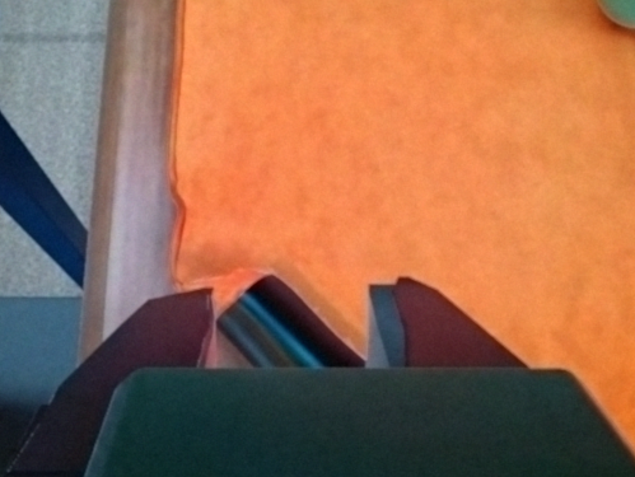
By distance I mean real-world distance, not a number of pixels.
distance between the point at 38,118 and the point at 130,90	908 mm.
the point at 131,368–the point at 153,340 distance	8 mm.
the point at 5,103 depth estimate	1030 mm.
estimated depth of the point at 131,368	83 mm.
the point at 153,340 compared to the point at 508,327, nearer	The point at 153,340.
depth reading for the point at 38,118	1026 mm.
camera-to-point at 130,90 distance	205 mm.
